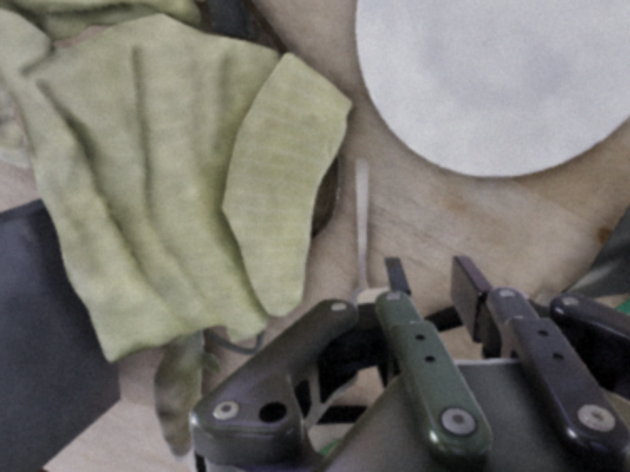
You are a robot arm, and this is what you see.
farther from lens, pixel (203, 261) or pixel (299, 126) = pixel (203, 261)
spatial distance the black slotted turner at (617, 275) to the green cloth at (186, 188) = 276 mm
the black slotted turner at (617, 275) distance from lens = 218 mm
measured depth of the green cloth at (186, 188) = 244 mm
